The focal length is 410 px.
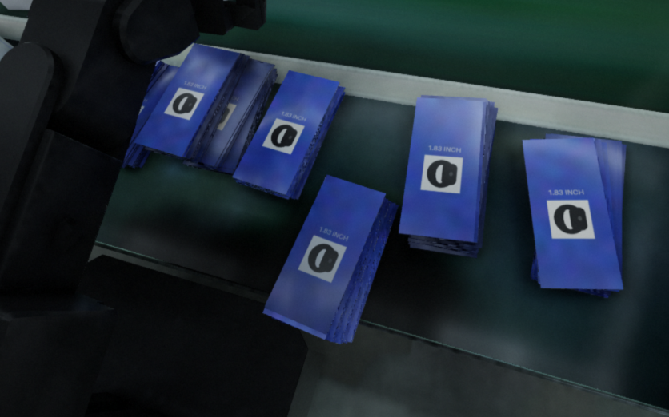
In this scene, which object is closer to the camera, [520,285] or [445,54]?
[520,285]

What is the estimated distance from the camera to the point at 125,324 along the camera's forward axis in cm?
88.4

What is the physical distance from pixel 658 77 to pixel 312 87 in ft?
1.149

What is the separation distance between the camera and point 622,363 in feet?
1.030

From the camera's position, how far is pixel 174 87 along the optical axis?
450mm

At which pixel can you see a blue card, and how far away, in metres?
[300, 97], 0.429 metres

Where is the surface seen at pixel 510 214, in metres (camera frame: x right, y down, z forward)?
(0.163, 0.006, 0.375)

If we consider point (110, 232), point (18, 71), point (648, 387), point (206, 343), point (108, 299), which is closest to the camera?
point (18, 71)

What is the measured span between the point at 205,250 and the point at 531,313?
1.010 feet

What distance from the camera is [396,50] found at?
0.473 metres

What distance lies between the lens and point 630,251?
34.6cm

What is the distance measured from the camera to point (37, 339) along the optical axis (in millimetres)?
235

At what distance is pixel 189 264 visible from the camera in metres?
0.403

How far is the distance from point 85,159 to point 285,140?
18.2 centimetres

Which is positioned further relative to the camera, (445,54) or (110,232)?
(445,54)

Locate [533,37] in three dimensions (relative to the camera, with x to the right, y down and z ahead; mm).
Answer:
(220, -189, 453)

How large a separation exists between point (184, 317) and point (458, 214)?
0.723m

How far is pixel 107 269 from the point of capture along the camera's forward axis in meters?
0.943
